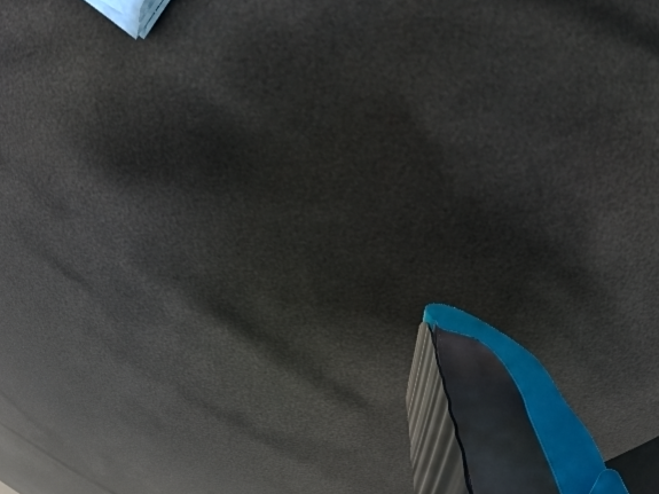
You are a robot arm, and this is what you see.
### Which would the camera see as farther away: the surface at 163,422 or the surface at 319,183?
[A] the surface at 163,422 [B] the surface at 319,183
A

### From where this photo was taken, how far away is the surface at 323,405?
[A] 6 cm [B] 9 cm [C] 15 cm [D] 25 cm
D

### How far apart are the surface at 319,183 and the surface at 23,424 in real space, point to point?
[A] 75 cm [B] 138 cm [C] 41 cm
C

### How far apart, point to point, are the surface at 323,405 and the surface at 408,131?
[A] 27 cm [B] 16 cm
B

